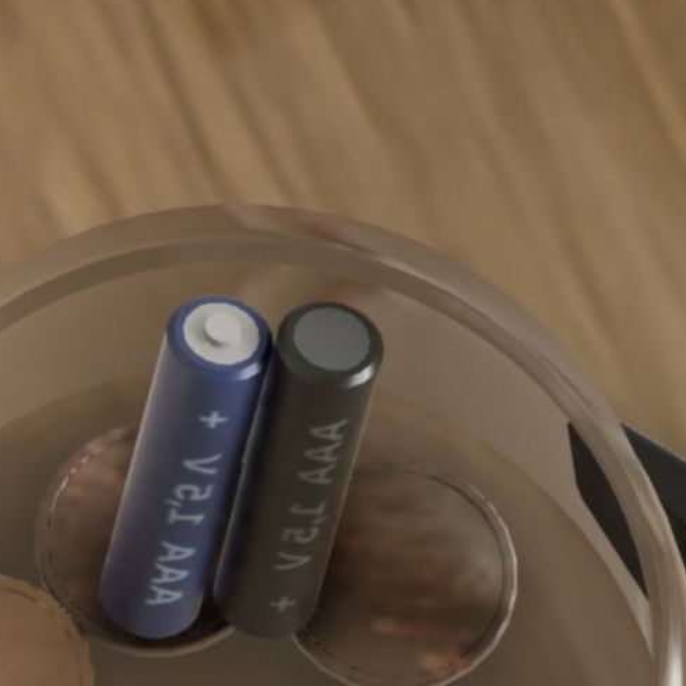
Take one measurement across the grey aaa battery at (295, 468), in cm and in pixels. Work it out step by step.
Actual span ≈ 1.0 cm
Opposite edges: (246, 456), (349, 482)
Span in pixels = √((349 - 246)² + (482 - 456)²) = 106 px
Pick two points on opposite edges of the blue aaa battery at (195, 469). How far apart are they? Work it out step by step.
Actual span ≈ 1.0 cm
Opposite edges: (134, 452), (235, 480)
Span in pixels = √((235 - 134)² + (480 - 452)²) = 105 px
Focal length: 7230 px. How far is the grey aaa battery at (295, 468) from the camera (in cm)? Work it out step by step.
Depth = focal length · actual span / span in pixels = 7230 · 1.0 / 106 = 68.2 cm
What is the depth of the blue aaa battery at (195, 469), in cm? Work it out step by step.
Depth = focal length · actual span / span in pixels = 7230 · 1.0 / 105 = 68.9 cm
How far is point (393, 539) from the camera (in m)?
0.71
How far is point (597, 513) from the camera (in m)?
0.70
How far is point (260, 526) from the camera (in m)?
0.69
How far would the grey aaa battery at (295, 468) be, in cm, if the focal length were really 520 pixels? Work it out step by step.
Depth = focal length · actual span / span in pixels = 520 · 1.0 / 106 = 4.9 cm
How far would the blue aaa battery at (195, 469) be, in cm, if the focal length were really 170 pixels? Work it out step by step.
Depth = focal length · actual span / span in pixels = 170 · 1.0 / 105 = 1.6 cm
